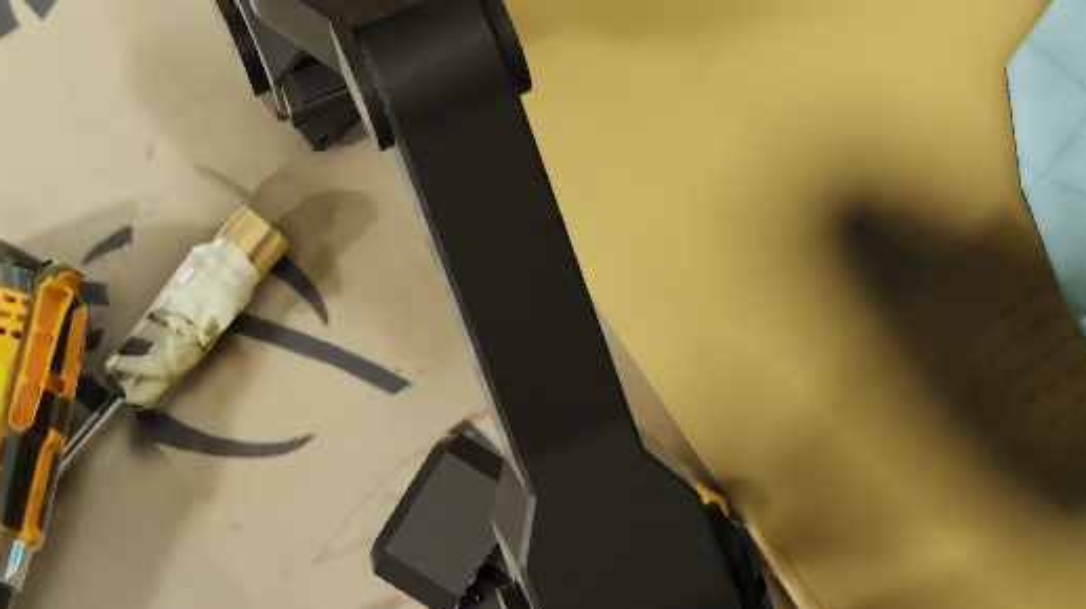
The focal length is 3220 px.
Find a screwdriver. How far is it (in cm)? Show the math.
Pixel: (188, 339)
Edge pixels: (134, 326), (190, 369)
Apparent size = √((190 - 134)² + (369 - 326)²) = 71 px
Actual size ≈ 2.9 cm
Depth = focal length · actual size / apparent size = 3220 · 2.9 / 71 = 131.5 cm
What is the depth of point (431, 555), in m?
1.189
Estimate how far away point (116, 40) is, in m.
1.353
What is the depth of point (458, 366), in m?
1.336
